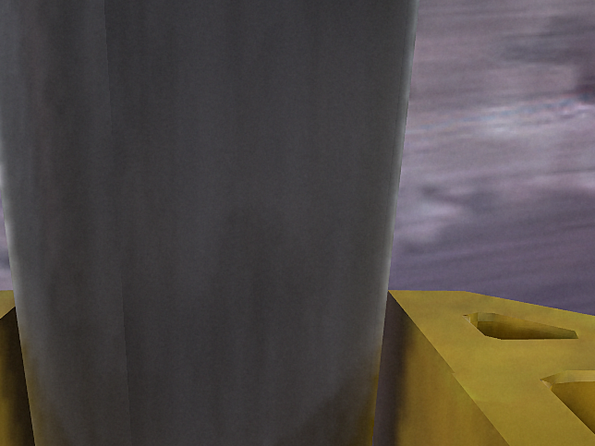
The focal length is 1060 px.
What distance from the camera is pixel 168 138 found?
4.8 cm

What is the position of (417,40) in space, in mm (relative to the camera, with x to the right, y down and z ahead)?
(22, -33, 192)

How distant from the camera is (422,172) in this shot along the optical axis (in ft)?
0.664

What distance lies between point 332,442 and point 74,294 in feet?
0.060

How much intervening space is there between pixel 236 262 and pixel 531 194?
0.166 meters

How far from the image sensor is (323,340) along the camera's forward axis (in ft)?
0.188

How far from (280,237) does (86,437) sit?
0.018 metres

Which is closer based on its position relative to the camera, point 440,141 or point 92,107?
point 92,107

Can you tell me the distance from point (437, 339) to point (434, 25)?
0.141 metres

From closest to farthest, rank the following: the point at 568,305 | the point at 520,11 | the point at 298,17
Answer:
the point at 298,17, the point at 520,11, the point at 568,305

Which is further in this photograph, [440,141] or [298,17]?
[440,141]

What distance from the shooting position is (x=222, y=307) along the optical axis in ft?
0.174

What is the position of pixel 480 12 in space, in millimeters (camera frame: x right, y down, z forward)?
(33, -38, 193)

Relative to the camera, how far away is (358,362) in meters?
0.061

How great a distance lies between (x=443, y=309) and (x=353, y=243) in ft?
0.040

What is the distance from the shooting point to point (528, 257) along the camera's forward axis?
215mm

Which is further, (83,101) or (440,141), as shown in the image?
(440,141)

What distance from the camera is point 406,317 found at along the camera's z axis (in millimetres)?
64

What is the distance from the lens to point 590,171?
0.693ft

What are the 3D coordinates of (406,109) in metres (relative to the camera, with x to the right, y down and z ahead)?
(0.006, -0.006, 0.058)

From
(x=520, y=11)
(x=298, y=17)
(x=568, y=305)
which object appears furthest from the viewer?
(x=568, y=305)

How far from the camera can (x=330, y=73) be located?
0.049 metres
